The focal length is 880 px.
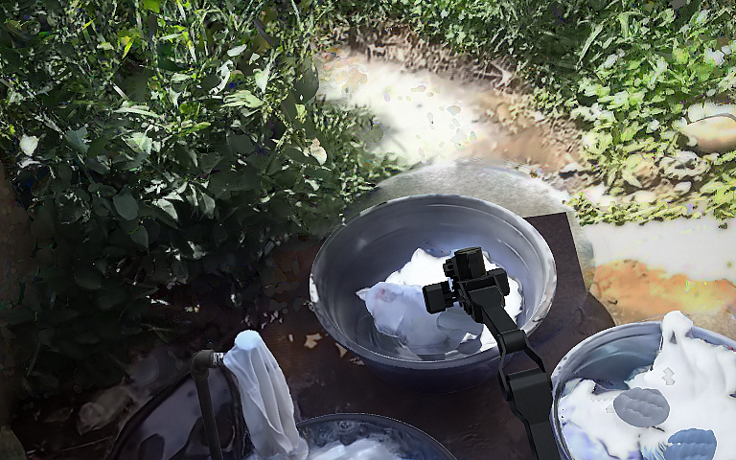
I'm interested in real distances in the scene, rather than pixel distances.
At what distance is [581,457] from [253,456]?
0.640 metres

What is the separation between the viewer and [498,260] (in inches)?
85.70

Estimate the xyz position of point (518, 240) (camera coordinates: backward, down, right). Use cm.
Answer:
(-210.3, 2.4, 36.2)

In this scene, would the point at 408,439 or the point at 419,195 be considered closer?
the point at 408,439

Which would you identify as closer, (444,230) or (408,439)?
(408,439)

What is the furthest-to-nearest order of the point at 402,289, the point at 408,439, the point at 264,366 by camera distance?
the point at 402,289 → the point at 408,439 → the point at 264,366

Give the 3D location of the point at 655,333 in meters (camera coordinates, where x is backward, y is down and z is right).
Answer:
(-1.904, 0.226, 0.626)

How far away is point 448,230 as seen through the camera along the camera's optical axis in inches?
87.79

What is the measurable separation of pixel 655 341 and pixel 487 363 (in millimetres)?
368

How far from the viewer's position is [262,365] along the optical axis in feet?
4.663

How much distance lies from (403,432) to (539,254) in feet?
1.871

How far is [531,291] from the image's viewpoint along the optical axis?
204.6 centimetres

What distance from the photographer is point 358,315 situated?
219.0cm

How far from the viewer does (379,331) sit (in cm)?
204.6

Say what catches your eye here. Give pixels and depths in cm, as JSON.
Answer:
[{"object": "draped cloth", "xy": [276, 409], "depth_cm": 150.0}, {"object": "wash basin", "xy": [354, 428], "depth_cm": 174.0}, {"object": "water tap", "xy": [196, 360], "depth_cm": 143.4}]

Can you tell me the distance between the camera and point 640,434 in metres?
1.785

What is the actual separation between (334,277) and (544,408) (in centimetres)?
74.9

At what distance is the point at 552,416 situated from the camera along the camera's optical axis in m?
1.752
